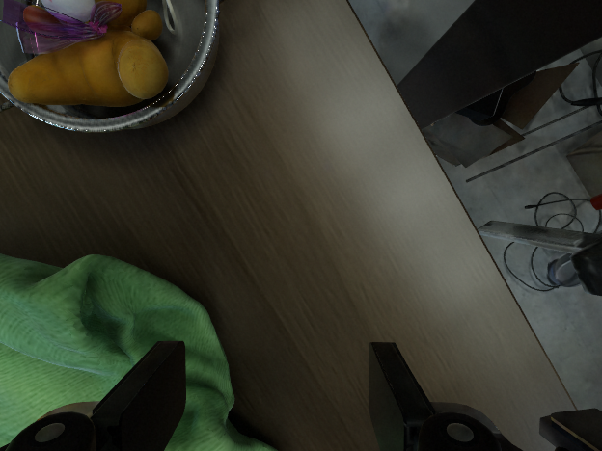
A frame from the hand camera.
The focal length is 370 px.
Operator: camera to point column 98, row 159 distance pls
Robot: About 176 mm.
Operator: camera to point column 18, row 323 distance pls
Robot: About 137 mm.
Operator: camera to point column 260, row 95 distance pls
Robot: About 174 mm.
